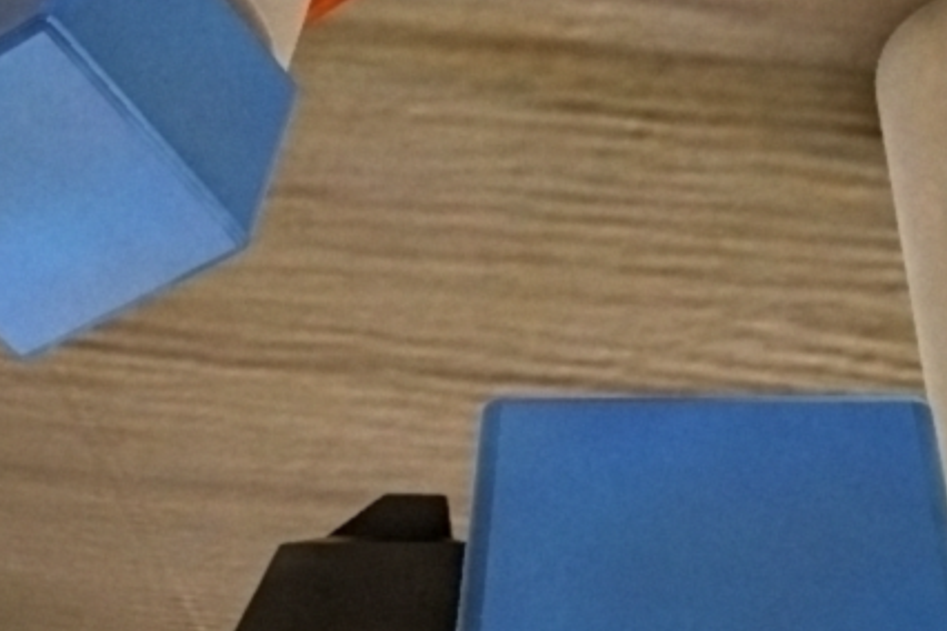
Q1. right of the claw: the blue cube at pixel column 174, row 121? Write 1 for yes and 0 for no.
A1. 0

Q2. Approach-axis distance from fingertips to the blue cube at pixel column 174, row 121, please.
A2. It's 2.3 in.

